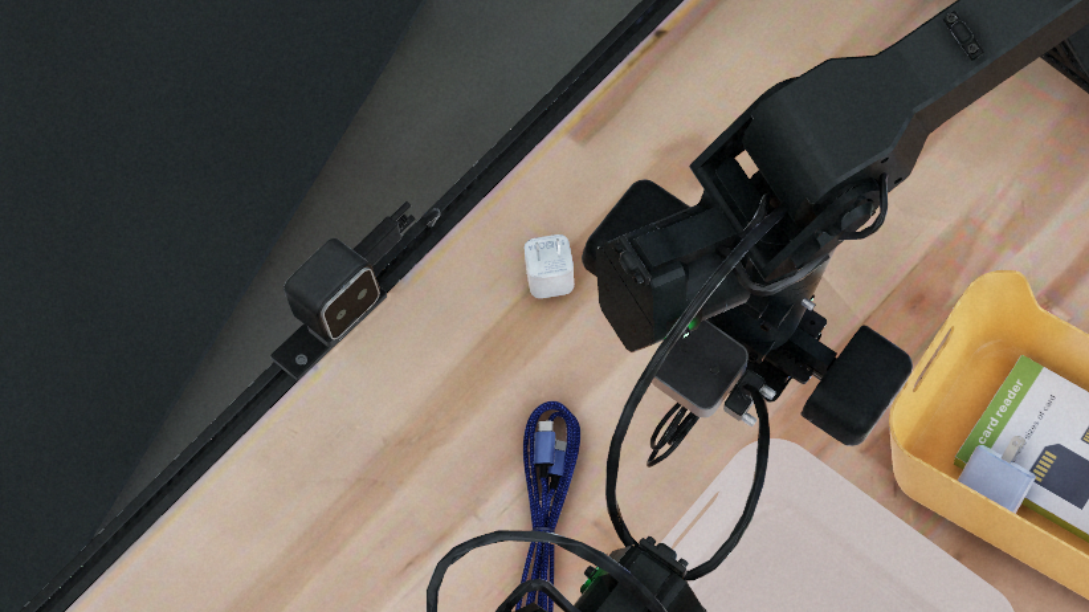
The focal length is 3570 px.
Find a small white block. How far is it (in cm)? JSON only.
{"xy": [558, 280], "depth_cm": 217.5}
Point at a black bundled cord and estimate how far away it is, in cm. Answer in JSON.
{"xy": [673, 429], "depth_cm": 201.1}
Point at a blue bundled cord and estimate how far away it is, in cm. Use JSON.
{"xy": [563, 456], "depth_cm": 214.6}
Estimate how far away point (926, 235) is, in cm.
221.6
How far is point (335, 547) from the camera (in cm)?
212.9
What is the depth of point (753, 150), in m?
1.817
